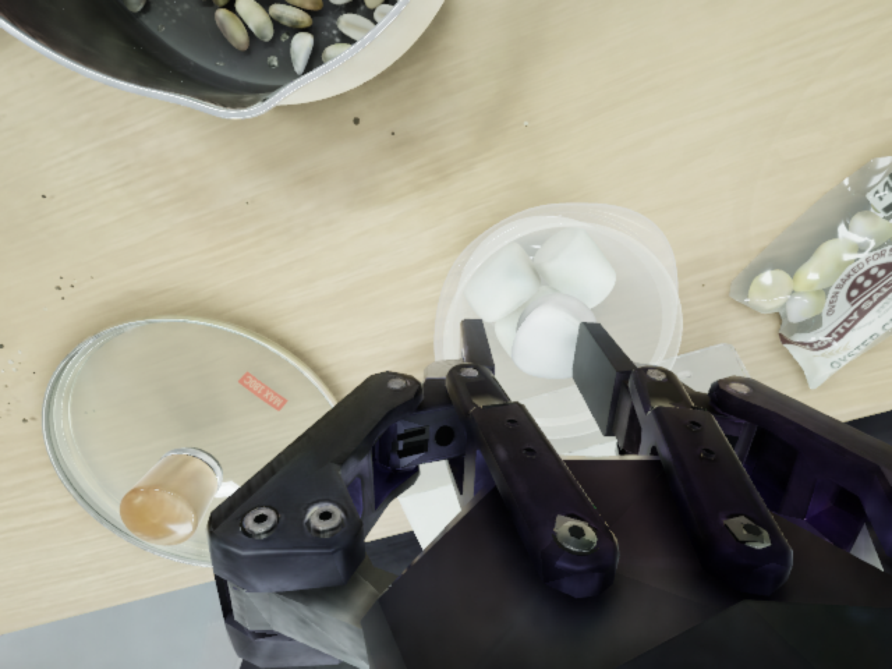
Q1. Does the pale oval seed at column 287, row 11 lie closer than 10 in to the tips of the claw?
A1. Yes.

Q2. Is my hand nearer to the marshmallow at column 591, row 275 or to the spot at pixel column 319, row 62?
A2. The marshmallow at column 591, row 275.

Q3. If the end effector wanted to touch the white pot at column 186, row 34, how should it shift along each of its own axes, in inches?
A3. Left: 5.2 in; up: 4.1 in; forward: 3.1 in.

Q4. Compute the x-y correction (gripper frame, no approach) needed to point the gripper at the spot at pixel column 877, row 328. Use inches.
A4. Right: 7.2 in; down: 0.8 in.

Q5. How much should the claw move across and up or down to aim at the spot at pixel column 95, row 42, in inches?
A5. Left: 5.6 in; up: 3.7 in.

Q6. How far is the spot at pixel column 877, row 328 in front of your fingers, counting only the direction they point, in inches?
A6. About 2.4 in.

